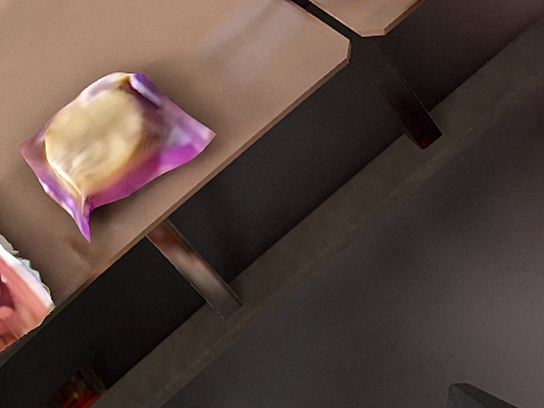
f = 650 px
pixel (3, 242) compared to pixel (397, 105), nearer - pixel (3, 242)
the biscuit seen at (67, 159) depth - 22.3 centimetres
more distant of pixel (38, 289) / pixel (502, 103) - pixel (502, 103)
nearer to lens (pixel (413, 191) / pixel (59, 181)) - pixel (59, 181)
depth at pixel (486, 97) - 70.1 centimetres
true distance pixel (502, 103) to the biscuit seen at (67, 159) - 56.7 centimetres
